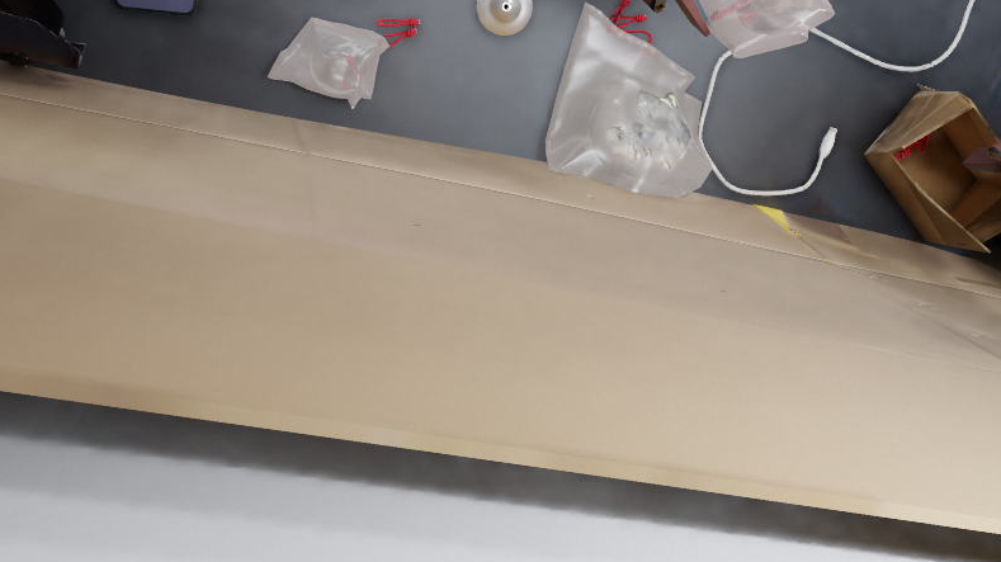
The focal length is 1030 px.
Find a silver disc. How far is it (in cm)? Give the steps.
Location: (491, 1)
Opposite edges: (477, 6), (532, 6)
Span in the image = 532 - 477 = 55 px
True span: about 5.2 cm
Depth = focal length * true span / span in the image = 1030 * 5.2 / 55 = 97.4 cm
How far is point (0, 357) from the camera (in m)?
0.325
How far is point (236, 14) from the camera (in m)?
0.930
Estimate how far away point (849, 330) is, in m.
0.664
